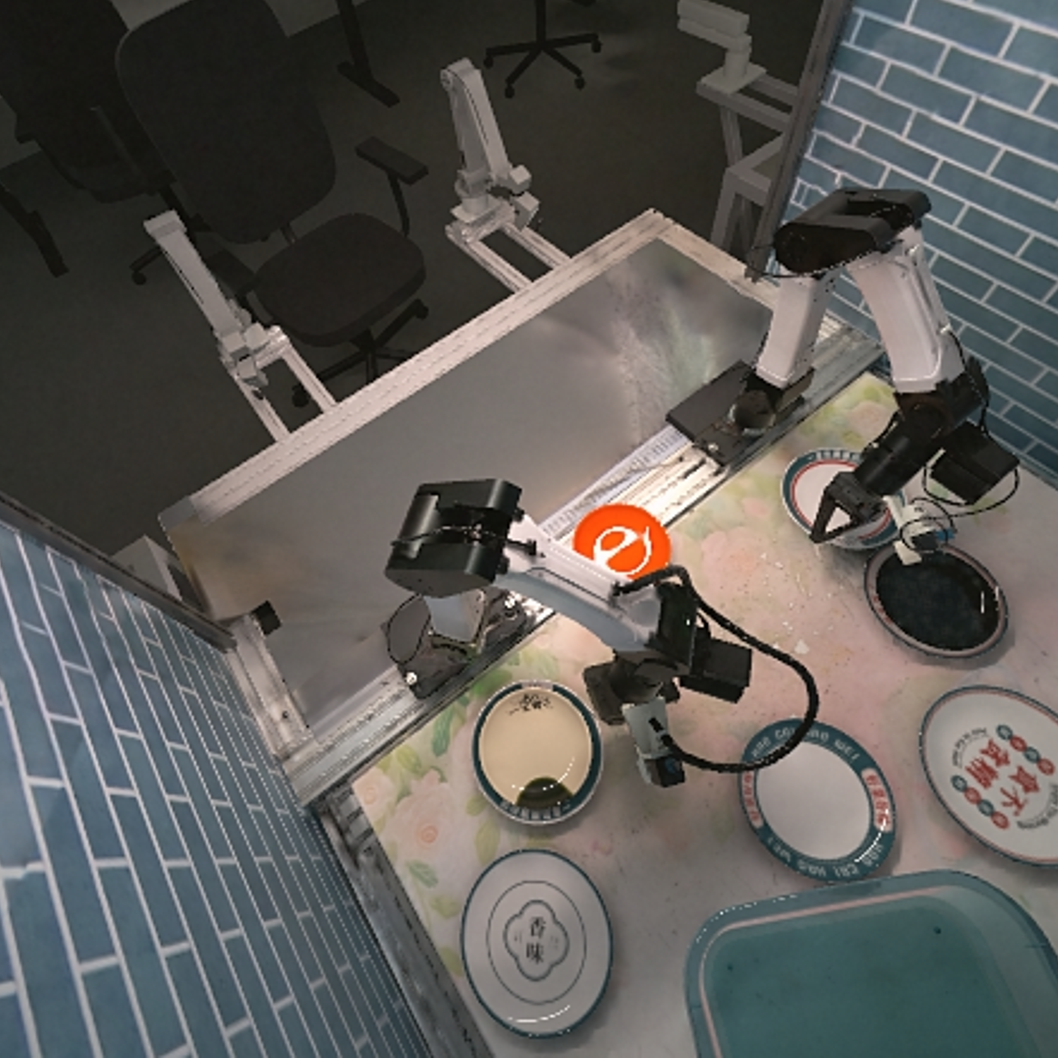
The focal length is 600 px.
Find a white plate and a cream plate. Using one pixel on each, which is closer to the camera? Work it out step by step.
White plate: pixel (822, 807), depth: about 74.6 cm
Cream plate: pixel (527, 728), depth: about 83.4 cm
Compare the depths: 74.6 < 83.4
Closer: white plate
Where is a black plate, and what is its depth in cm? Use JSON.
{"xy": [970, 618], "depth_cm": 83.1}
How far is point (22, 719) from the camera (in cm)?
43.9
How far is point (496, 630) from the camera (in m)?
0.895
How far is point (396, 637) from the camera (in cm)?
91.0
